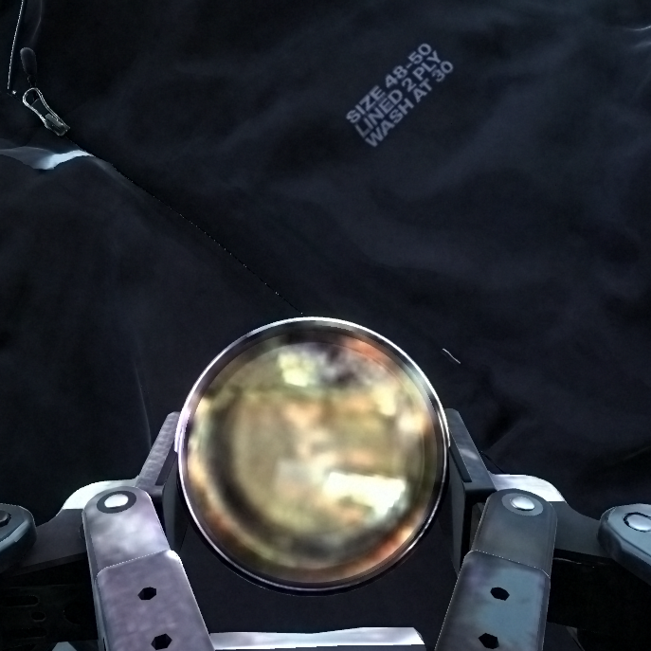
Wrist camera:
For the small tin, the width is 58 millimeters.
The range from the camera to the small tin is 134 millimeters.
